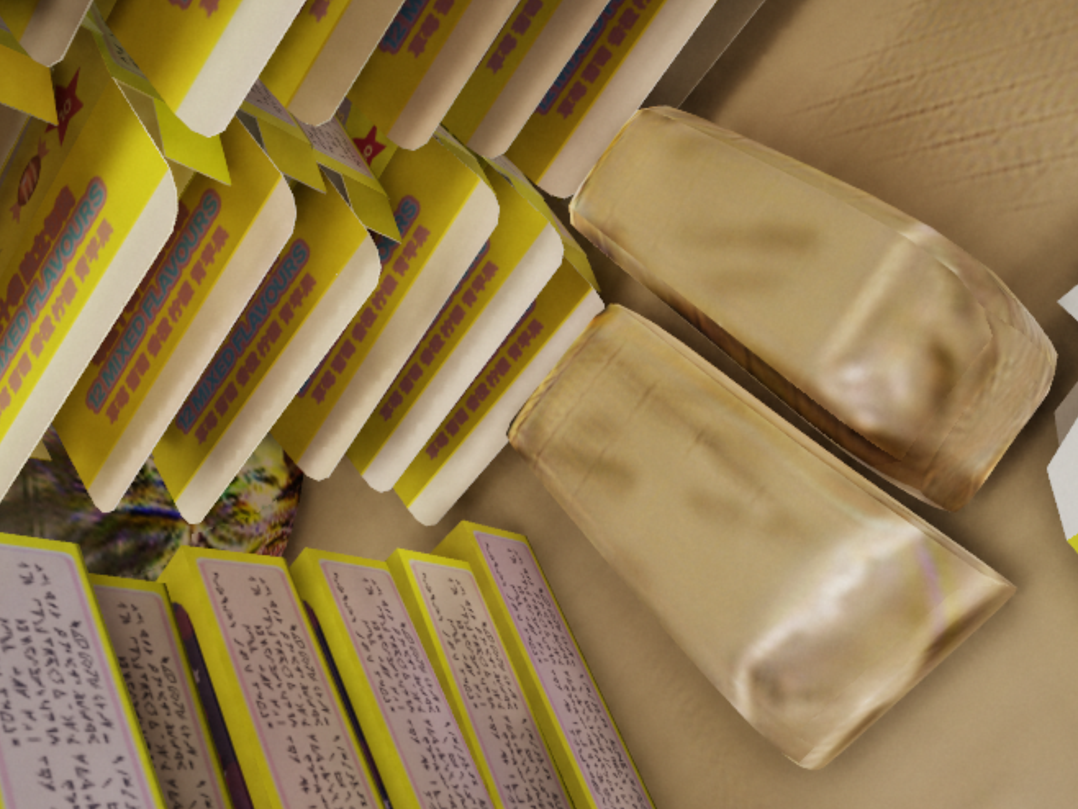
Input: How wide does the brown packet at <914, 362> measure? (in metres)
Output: 0.042
